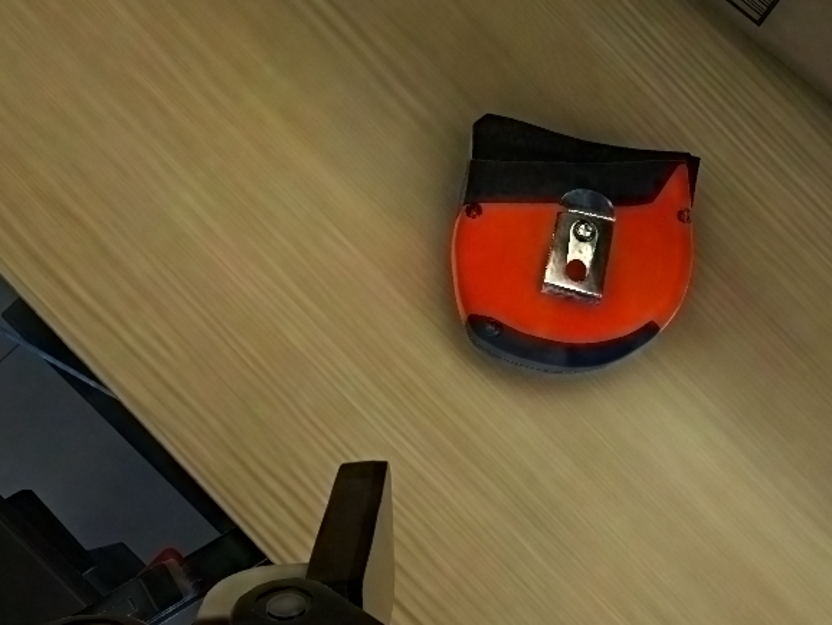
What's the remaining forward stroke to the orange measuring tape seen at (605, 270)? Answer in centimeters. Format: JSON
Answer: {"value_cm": 16.5}
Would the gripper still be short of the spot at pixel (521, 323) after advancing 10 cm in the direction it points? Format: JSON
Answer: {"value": true}
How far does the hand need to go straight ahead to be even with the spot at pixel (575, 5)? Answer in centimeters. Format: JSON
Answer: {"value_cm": 25.2}
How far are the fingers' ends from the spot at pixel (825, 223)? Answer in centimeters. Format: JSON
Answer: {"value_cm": 24.5}
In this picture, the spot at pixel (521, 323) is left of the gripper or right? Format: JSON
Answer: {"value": "left"}
